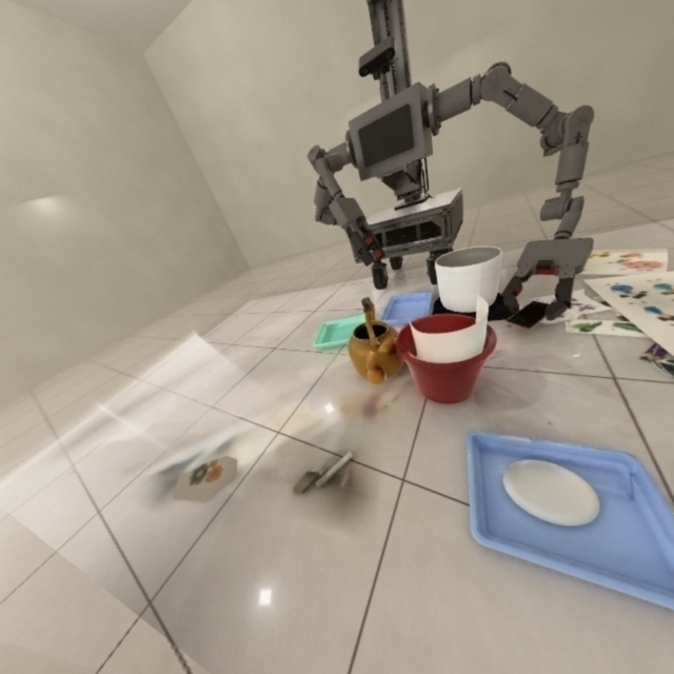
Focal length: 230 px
[request] Quick one: the red bucket near (438, 389) or the blue tray near (615, 539), which is farther out from the camera?
(A) the red bucket
(B) the blue tray
[reply] A
[request] Depth to the white pot near (468, 279), please.
(A) 35.1 in
(B) 52.3 in
(C) 116.2 in
(D) 77.9 in
[reply] A
[request] Find the distance between the butterfly decal sheet near (577, 305) and the white pot near (468, 279).
(A) 31.0 in
(B) 14.7 in
[reply] B
[request] The surface at (594, 258) is how far from the red bucket near (438, 389)?
(A) 75.0 in
(B) 128.9 in
(C) 43.6 in
(D) 25.4 in
[reply] C
[request] At what distance from the camera does the floral print sheet near (615, 257) appear?
(A) 73.4 in
(B) 39.2 in
(C) 11.2 in
(D) 20.9 in
[reply] B
[request] Compute the depth of the black phone near (533, 317) in camera coordinates.
(A) 19.0 in
(B) 30.8 in
[reply] B
[request] Guess how far the butterfly decal sheet near (577, 305) is from the lens.
(A) 129.5 in
(B) 81.4 in
(C) 32.1 in
(D) 51.1 in
[reply] C
[request] I'd like the distance from the camera to the surface at (423, 302).
(A) 269.8 in
(B) 83.2 in
(C) 149.8 in
(D) 46.2 in
[reply] D
